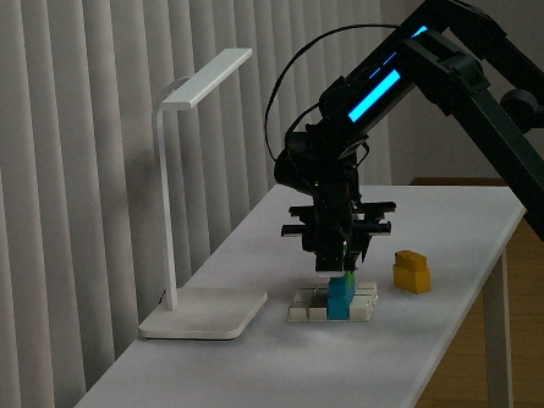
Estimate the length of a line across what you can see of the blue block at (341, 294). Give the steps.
Actual size ≈ 6.5 cm
Edge pixels: (341, 278), (341, 319)
Apparent size = 319 - 278 = 41 px
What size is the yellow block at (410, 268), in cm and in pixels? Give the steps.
Actual size ≈ 7.1 cm
Edge pixels: (410, 250), (412, 292)
Apparent size = √((412 - 410)² + (292 - 250)²) = 42 px
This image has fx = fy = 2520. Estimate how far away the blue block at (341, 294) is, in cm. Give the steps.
Distance = focal length · actual size / apparent size = 2520 · 6.5 / 41 = 399.5 cm
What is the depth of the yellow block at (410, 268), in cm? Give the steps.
Distance = focal length · actual size / apparent size = 2520 · 7.1 / 42 = 426.0 cm
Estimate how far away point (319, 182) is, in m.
3.891
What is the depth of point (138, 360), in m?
3.896
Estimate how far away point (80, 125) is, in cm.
388.2
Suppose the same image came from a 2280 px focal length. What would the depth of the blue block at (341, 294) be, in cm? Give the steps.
Distance = focal length · actual size / apparent size = 2280 · 6.5 / 41 = 361.5 cm
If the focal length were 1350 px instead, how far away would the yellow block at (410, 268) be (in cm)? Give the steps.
Distance = focal length · actual size / apparent size = 1350 · 7.1 / 42 = 228.2 cm
